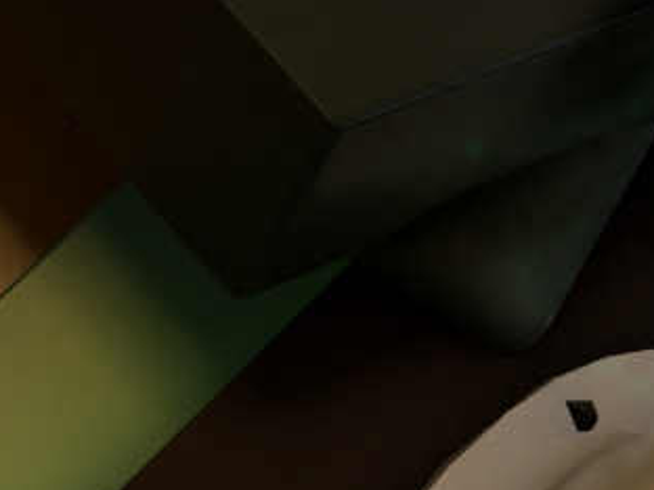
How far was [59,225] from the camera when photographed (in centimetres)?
41.1

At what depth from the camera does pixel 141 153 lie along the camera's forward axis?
32.8 cm

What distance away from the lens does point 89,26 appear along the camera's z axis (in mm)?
308

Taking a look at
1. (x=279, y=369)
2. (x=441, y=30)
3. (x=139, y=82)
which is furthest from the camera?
(x=279, y=369)

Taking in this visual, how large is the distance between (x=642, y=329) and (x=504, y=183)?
0.186 feet

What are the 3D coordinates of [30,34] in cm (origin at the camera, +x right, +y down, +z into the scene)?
(-6.2, -4.4, 33.4)

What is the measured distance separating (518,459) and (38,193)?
14.9 cm

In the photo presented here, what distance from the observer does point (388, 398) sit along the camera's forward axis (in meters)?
0.353

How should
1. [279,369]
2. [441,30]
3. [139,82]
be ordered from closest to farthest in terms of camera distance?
[441,30]
[139,82]
[279,369]

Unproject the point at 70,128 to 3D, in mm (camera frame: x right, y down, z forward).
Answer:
(-68, -31, 421)

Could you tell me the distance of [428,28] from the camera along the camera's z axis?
0.881 ft

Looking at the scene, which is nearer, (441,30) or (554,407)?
(441,30)

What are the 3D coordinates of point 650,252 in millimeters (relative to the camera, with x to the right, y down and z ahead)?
(80, 2, 382)

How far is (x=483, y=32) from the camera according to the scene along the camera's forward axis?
271 mm

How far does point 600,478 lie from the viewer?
322mm

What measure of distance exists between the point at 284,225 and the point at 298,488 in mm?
72

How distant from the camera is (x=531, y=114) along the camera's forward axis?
1.018 feet

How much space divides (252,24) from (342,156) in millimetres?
28

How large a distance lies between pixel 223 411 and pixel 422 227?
60 mm

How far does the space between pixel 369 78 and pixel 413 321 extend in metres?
0.110

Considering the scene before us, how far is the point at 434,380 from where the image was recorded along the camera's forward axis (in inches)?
14.07

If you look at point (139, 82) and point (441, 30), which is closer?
point (441, 30)
